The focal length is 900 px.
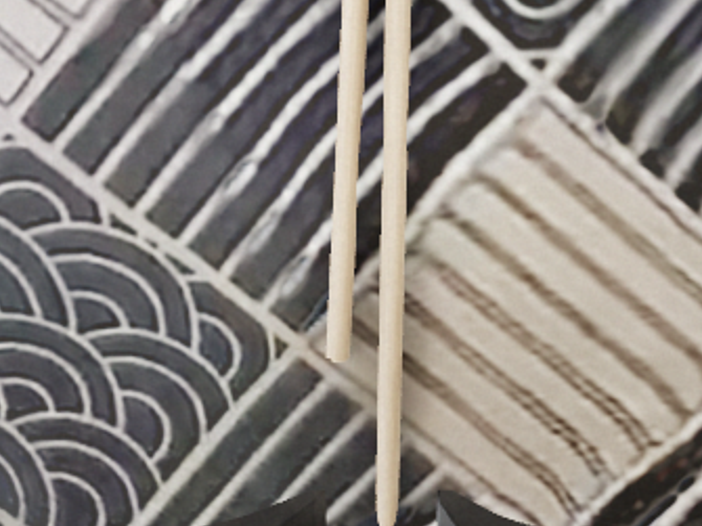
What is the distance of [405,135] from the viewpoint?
0.184 metres

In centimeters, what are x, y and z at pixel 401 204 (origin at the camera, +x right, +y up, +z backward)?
(1.1, 1.2, -18.7)

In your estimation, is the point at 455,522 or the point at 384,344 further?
the point at 384,344

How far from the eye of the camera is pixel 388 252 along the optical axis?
0.620ft

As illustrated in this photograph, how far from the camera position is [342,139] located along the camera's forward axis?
18.5 cm

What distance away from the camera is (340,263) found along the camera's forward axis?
0.190 m

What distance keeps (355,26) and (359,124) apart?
19 mm

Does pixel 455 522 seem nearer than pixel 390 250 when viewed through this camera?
Yes

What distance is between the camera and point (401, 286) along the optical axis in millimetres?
191

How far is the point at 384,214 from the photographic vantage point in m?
0.188

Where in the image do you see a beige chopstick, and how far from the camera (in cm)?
(392,342), 19.3 cm

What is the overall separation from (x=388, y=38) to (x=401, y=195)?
1.25 inches

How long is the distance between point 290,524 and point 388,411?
77 millimetres

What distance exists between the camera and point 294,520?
12.4cm

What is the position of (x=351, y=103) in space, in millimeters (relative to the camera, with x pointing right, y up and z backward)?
(0, 32, -183)

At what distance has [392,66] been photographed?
0.593ft
